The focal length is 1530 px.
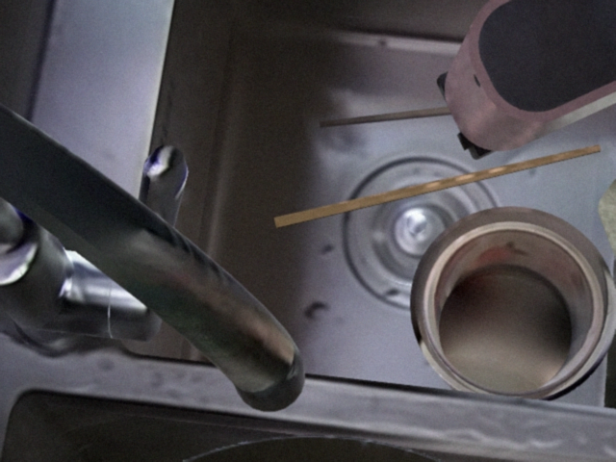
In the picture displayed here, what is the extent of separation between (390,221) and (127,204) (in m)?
0.60

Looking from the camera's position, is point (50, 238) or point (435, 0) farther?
point (435, 0)

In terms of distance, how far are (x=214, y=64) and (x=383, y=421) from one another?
1.100 ft

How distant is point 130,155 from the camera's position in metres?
0.87

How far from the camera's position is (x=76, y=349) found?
0.83m

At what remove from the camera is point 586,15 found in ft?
1.77

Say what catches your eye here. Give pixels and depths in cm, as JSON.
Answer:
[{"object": "cup", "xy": [533, 300], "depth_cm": 103.0}, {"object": "long wooden chopstick", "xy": [349, 206], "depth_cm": 105.9}, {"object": "kitchen tap spout", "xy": [144, 252], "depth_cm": 47.2}]

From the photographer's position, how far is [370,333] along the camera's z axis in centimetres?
104.1

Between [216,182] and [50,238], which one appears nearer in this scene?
[50,238]

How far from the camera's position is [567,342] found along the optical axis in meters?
1.02

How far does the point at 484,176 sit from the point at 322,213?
0.12m

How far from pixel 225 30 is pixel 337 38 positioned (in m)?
0.08

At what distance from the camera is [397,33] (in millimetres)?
1102

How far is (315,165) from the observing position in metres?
1.08

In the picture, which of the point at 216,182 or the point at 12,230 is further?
the point at 216,182

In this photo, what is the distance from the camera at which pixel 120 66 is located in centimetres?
88.3

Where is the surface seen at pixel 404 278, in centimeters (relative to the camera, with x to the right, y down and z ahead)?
(6.6, 3.3, 104.9)

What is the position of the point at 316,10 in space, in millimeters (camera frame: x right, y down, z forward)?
(6, -158, 1095)
